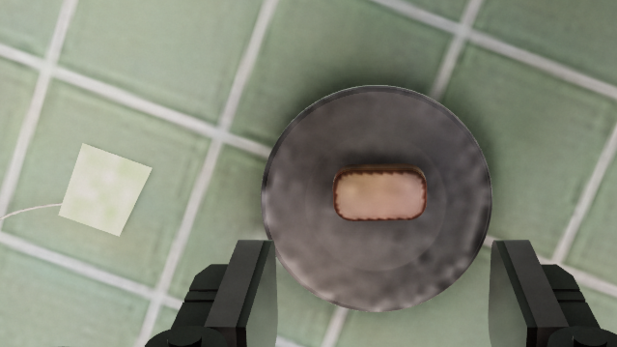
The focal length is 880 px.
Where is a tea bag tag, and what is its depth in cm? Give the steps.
Position in the image: (108, 209)
Opposite edges: (72, 219), (82, 143)
Size in the image = sqrt((82 - 72)^2 + (219 - 143)^2) = 77 px
Physical size ≈ 2.1 cm
Depth = focal length * physical size / size in the image = 880 * 2.1 / 77 = 24.0 cm
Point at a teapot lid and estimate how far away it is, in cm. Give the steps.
Position in the image: (332, 216)
Opposite edges: (260, 198), (492, 198)
Size in the image = 492 - 260 = 232 px
Physical size ≈ 5.9 cm
Depth = focal length * physical size / size in the image = 880 * 5.9 / 232 = 22.4 cm
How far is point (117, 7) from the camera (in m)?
0.229
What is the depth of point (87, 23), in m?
0.230
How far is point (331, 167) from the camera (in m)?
0.222
